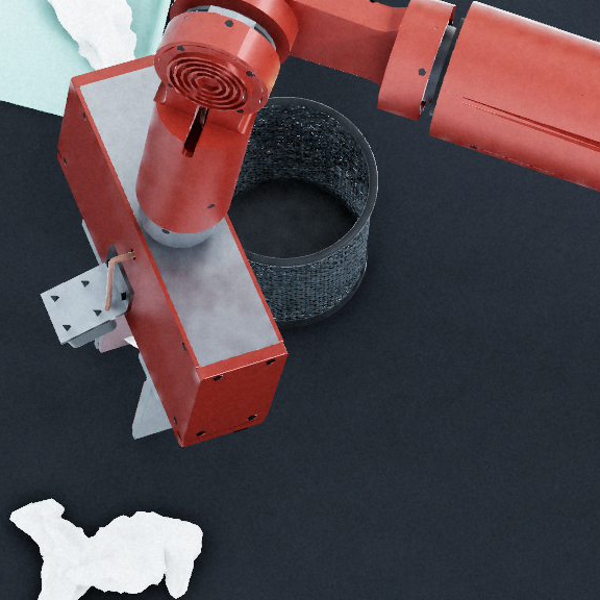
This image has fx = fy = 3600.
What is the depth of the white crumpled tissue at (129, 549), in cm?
178.9
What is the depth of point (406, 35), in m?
1.500
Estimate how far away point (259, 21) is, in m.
1.509
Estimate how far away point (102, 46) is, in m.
1.894
